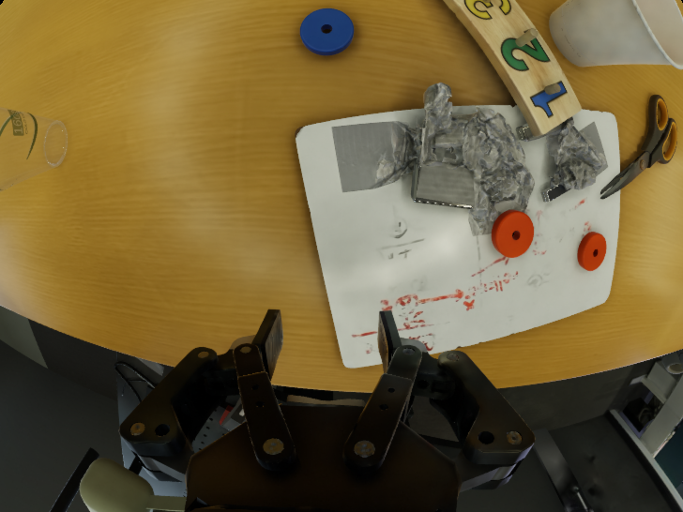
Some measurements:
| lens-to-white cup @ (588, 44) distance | 12.5 cm |
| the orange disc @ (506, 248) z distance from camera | 20.1 cm |
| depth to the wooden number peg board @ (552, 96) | 15.3 cm |
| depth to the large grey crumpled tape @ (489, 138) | 17.3 cm |
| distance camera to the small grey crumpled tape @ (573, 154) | 17.5 cm |
